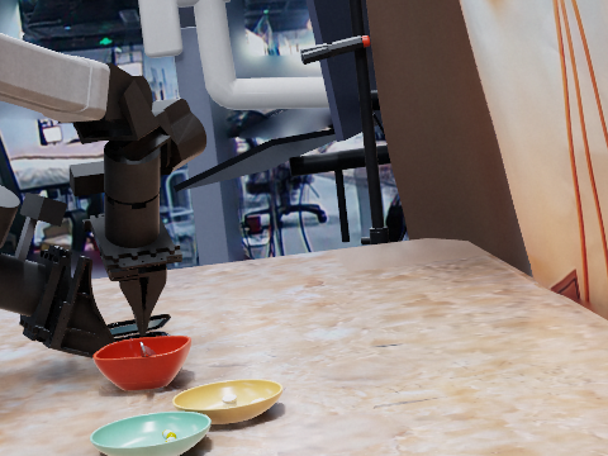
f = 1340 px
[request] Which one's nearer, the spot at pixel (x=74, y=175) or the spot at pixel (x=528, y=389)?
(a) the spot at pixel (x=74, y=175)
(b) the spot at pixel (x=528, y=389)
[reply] b
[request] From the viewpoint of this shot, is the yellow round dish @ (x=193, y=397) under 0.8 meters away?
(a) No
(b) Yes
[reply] a
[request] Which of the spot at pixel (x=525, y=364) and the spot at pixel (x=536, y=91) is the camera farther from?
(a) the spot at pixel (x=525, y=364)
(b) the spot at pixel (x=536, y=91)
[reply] b
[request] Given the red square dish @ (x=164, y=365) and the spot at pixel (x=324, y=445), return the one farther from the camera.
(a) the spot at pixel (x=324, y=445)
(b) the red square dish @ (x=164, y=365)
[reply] b
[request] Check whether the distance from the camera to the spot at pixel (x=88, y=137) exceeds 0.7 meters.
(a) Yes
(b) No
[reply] a
